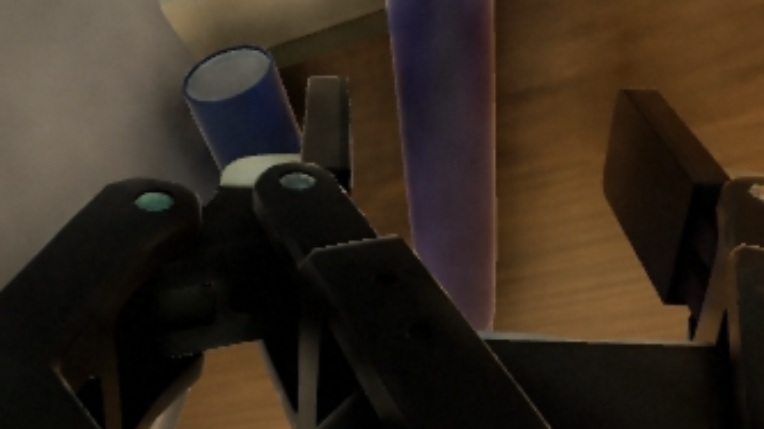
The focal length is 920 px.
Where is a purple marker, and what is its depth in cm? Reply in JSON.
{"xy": [430, 49], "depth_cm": 15.5}
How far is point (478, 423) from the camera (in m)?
0.077
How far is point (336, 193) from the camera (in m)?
0.120
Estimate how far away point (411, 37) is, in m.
0.156
